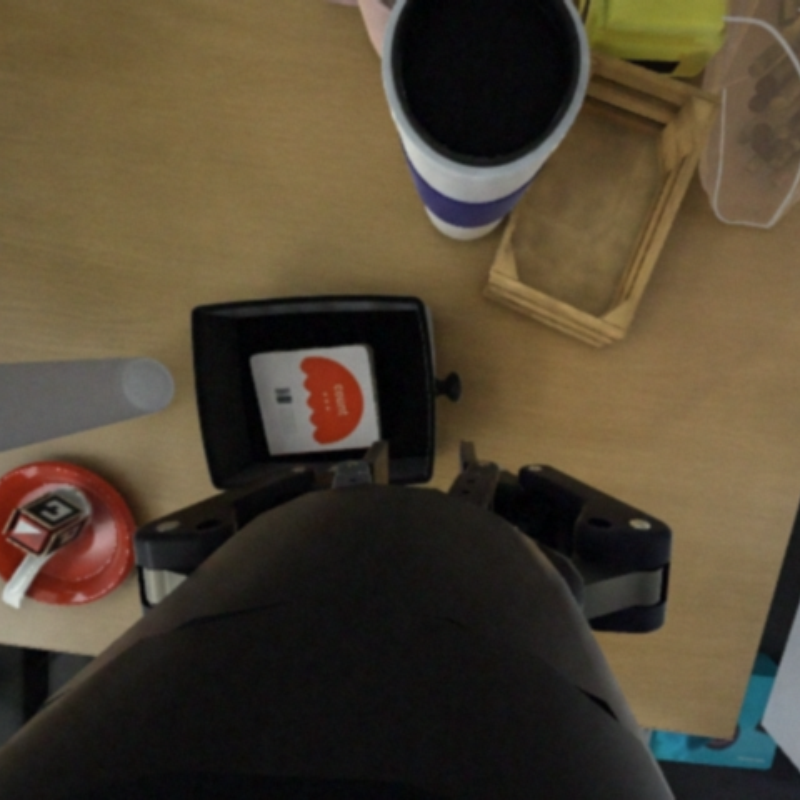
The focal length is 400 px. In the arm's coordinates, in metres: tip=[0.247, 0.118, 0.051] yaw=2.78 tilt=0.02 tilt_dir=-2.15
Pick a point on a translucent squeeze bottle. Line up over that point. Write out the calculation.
Translucent squeeze bottle: at (95, 387)
Spot straight below the gripper: (430, 426)
Error right in the image ~ -0.224 m
Error up in the image ~ 0.030 m
Image right, in the arm's axes = (cos(yaw), sin(yaw)) = (cos(2.78), sin(2.78)) = (-0.935, 0.354)
Image up, in the arm's axes = (-sin(yaw), cos(yaw)) = (-0.354, -0.935)
Move = error right * image right + error up * image up = -0.224 * (-0.935, 0.354) + 0.030 * (-0.354, -0.935) = (0.199, -0.107) m
Target = tip + move = (0.247, 0.118) + (0.199, -0.107) = (0.446, 0.011) m
Distance to move = sqrt(0.199**2 + (-0.107)**2) = 0.226 m
Lined up before the move (within 0.02 m)? 0.226 >= 0.02, so no
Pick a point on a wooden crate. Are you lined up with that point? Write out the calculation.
Wooden crate: at (597, 230)
Spot straight below the gripper: (430, 426)
Error right in the image ~ 0.137 m
Error up in the image ~ 0.150 m
Image right, in the arm's axes = (cos(yaw), sin(yaw)) = (cos(2.78), sin(2.78)) = (-0.935, 0.354)
Image up, in the arm's axes = (-sin(yaw), cos(yaw)) = (-0.354, -0.935)
Move = error right * image right + error up * image up = 0.137 * (-0.935, 0.354) + 0.150 * (-0.354, -0.935) = (-0.181, -0.092) m
Target = tip + move = (0.247, 0.118) + (-0.181, -0.092) = (0.066, 0.026) m
Distance to move = sqrt((-0.181)**2 + (-0.092)**2) = 0.203 m
Lined up (within 0.02 m)? 0.203 >= 0.02, so no
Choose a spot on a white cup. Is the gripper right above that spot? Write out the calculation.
White cup: at (465, 215)
Spot straight below the gripper: (430, 426)
Error right in the image ~ 0.024 m
Error up in the image ~ 0.135 m
Image right, in the arm's axes = (cos(yaw), sin(yaw)) = (cos(2.78), sin(2.78)) = (-0.935, 0.354)
Image up, in the arm's axes = (-sin(yaw), cos(yaw)) = (-0.354, -0.935)
Move = error right * image right + error up * image up = 0.024 * (-0.935, 0.354) + 0.135 * (-0.354, -0.935) = (-0.070, -0.118) m
Target = tip + move = (0.247, 0.118) + (-0.070, -0.118) = (0.177, 0.000) m
Distance to move = sqrt((-0.070)**2 + (-0.118)**2) = 0.137 m
Lined up (within 0.02 m)? 0.137 >= 0.02, so no
